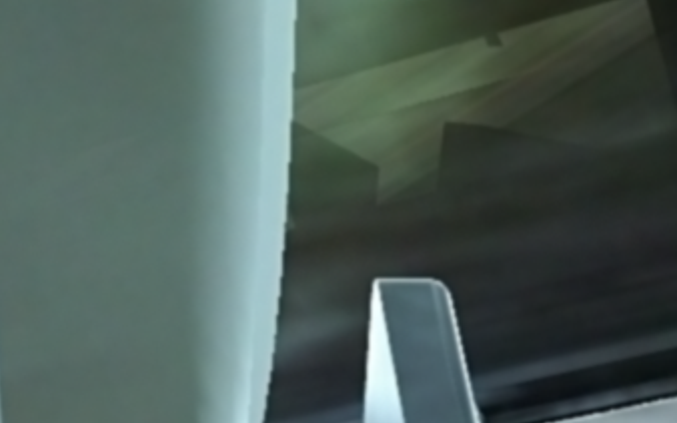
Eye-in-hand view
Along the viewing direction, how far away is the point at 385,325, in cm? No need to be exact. 17 centimeters
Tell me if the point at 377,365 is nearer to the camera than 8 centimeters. no
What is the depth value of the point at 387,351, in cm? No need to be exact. 16 centimeters
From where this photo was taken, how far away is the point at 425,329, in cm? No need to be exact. 17 centimeters
